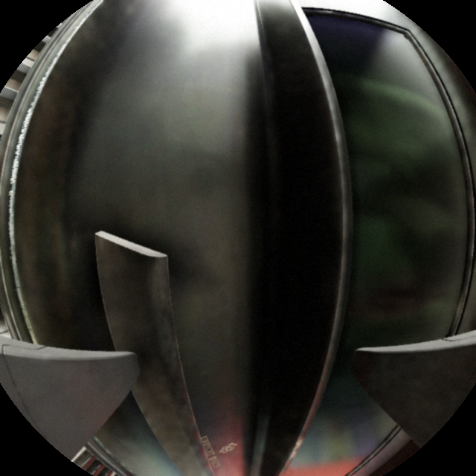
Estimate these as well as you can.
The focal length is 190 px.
(1) Which direction, left or right, aligns the end effector with pixel (375, 165)? Return JSON.
Solution: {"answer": "right"}
(2) How far to the left or right of where the gripper is pointing is pixel (335, 55)? [inches] Return JSON. Count right as positive.
Solution: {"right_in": 4.7}
(3) sideways offset pixel (416, 321) vs gripper
[inches] Return JSON. Count right as positive.
Solution: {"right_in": 8.1}
